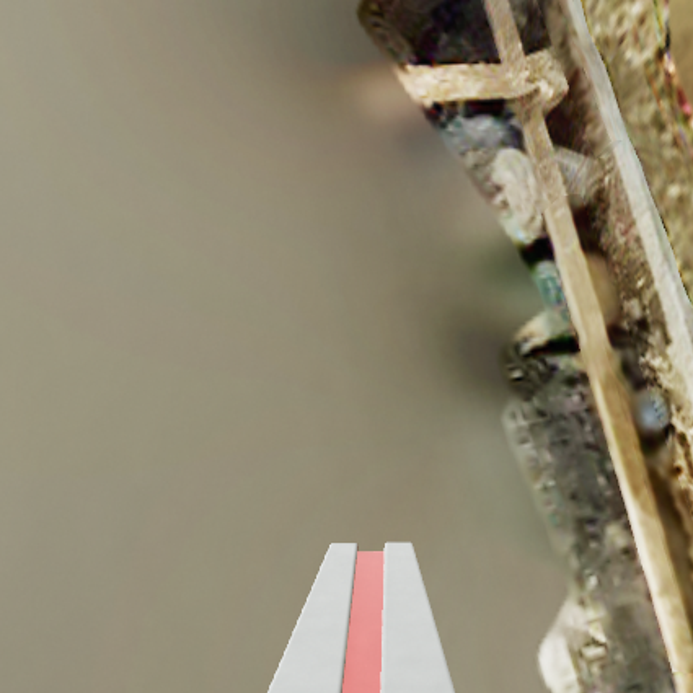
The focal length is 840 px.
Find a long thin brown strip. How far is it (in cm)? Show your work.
Pixel: (646, 480)
Opposite edges: (606, 442), (660, 424)
Size in the image = sqrt((660 - 606)^2 + (442 - 424)^2) = 57 px
True size: about 9.5 cm
Depth = focal length * true size / size in the image = 840 * 9.5 / 57 = 140.0 cm
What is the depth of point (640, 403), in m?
1.44
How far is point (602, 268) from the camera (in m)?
1.49
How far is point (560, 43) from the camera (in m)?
1.46
